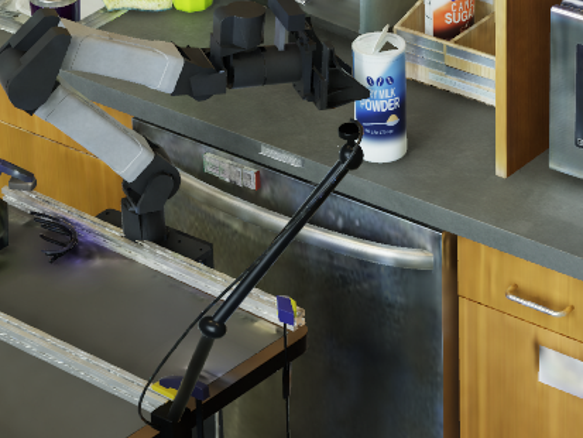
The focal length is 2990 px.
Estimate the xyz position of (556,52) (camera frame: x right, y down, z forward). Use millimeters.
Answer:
(375, -234, 4217)

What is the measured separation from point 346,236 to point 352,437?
395 millimetres

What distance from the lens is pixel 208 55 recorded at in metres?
4.276

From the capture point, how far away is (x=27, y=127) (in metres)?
4.824

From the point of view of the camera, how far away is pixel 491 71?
4.483m

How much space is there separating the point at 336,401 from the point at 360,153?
3.749ft

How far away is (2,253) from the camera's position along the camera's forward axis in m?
4.346

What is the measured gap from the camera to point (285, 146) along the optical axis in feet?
14.563

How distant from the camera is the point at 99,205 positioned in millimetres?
4794

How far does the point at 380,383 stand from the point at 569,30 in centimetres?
65.9

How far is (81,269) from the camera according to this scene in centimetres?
430.4

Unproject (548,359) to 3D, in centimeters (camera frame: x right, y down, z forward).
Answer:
(36.9, 20.2, 429.7)

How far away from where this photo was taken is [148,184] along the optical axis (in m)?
4.268

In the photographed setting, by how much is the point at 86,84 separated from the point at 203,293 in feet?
1.804

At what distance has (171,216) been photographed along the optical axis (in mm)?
4653

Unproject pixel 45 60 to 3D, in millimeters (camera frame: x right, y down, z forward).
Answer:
(-337, -218, 4107)
